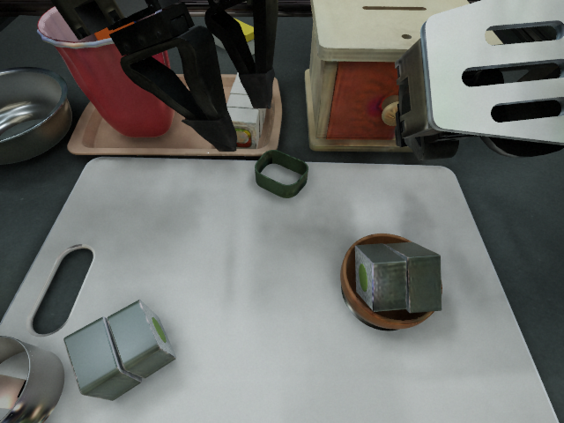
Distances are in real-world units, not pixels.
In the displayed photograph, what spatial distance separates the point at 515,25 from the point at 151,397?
10.49 inches

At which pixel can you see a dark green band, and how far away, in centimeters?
(294, 166), 30.1 centimeters

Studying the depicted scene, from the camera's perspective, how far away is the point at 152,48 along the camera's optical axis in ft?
0.506

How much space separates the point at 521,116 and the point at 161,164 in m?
0.286

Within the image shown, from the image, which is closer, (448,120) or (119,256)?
(448,120)

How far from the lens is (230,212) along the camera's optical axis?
0.912ft

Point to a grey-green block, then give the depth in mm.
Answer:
(372, 276), 186 mm

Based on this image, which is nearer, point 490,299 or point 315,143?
point 490,299

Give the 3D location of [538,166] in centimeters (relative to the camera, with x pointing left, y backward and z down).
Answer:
(-26.9, -32.5, -4.7)

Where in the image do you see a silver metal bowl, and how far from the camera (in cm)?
(30,90), 35.3 cm

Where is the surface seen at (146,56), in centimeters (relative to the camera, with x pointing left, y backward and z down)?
(7.0, -16.0, -8.0)

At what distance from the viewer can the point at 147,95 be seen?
0.951 ft

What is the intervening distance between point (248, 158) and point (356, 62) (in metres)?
0.137

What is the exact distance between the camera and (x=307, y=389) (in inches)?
7.78

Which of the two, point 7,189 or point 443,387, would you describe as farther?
point 7,189

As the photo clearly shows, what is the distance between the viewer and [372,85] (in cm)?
27.8

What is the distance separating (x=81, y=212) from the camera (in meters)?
0.275

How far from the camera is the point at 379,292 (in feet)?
0.615

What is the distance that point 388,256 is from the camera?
0.640 ft

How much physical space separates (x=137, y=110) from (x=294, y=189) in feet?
0.561
